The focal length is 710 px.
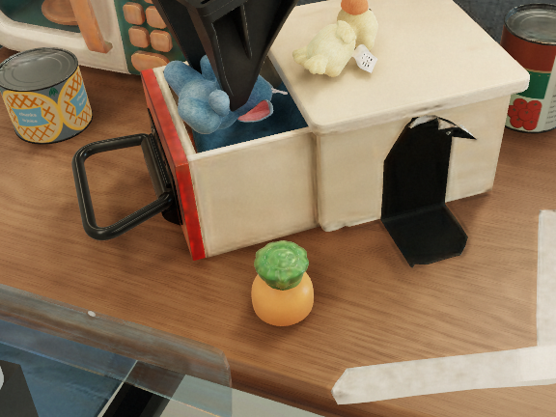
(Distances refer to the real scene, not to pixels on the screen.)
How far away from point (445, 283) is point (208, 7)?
0.734 feet

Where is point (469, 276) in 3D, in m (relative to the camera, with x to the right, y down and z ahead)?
(0.124, 0.044, 0.455)

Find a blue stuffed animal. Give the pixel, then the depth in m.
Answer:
(201, 98), 0.448 m

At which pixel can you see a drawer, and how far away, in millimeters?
[233,200], 454 millimeters

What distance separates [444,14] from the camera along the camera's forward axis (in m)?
0.505

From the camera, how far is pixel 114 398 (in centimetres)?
116.0

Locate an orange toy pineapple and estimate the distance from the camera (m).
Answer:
[284,302], 0.423 m

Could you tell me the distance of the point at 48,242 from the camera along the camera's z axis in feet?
1.640

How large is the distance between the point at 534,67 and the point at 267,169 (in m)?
0.226

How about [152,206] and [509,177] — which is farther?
[509,177]

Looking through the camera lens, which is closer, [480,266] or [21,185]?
[480,266]

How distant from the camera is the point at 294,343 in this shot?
425mm

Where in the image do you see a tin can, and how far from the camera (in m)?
(54, 80), 0.559 m

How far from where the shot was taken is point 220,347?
1.397 feet

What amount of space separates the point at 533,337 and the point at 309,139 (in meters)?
0.181

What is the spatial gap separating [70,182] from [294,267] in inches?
8.64

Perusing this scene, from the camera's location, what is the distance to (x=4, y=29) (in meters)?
0.663

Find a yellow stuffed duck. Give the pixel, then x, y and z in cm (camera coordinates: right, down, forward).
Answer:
(347, 34), at (4.4, -10.9, 44.1)

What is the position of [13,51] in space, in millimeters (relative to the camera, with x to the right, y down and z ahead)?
(-254, -151, 696)

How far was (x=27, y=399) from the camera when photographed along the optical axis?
0.270m

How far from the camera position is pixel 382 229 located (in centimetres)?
49.1

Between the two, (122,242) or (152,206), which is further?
(122,242)
